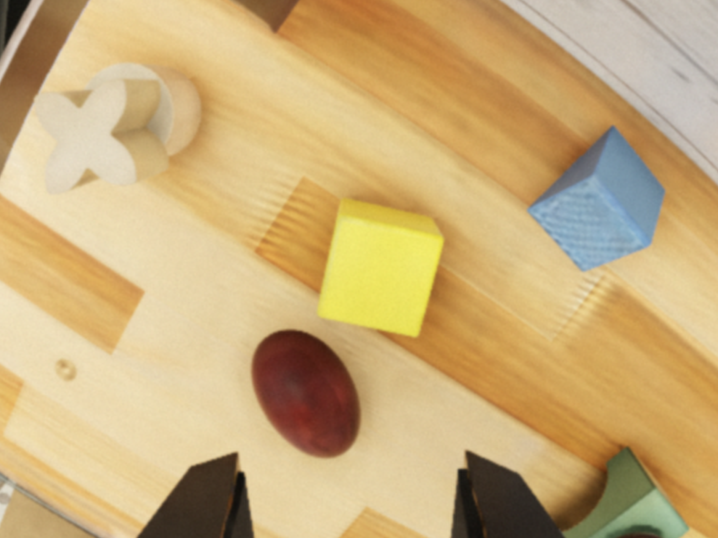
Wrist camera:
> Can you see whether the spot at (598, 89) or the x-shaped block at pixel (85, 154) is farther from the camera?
The spot at (598, 89)
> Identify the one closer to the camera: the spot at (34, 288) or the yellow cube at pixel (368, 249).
The yellow cube at pixel (368, 249)
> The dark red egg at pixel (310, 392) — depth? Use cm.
19.5 centimetres
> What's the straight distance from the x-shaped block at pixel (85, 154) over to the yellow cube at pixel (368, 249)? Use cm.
7.6 centimetres
